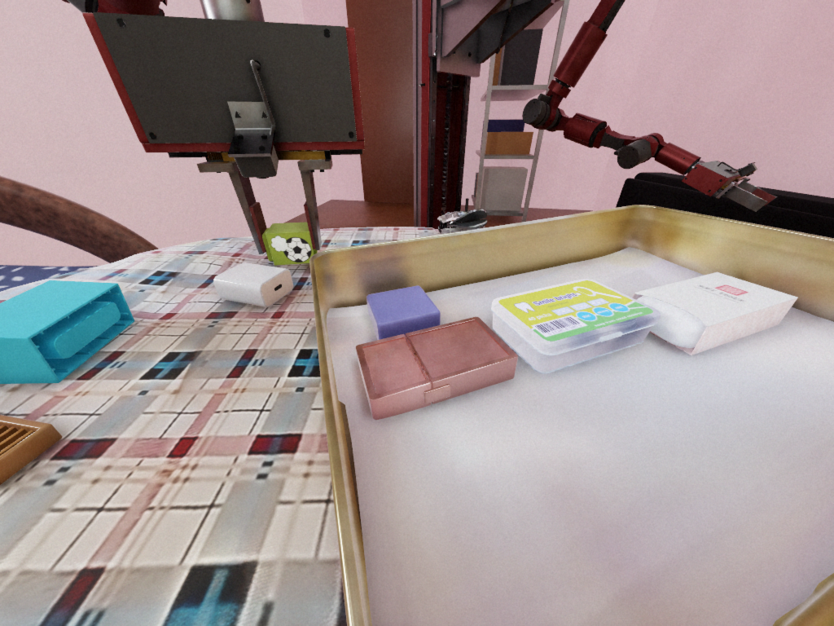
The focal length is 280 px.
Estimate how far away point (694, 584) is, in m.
0.071
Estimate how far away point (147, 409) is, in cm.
14.8
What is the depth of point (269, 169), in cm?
20.7
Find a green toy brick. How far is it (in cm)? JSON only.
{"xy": [287, 251], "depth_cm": 27.3}
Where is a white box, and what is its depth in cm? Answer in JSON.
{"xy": [734, 315], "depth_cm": 15.5}
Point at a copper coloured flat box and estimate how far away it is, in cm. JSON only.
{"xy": [429, 377], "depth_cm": 13.1}
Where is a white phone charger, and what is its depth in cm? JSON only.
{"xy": [278, 283], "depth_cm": 23.9}
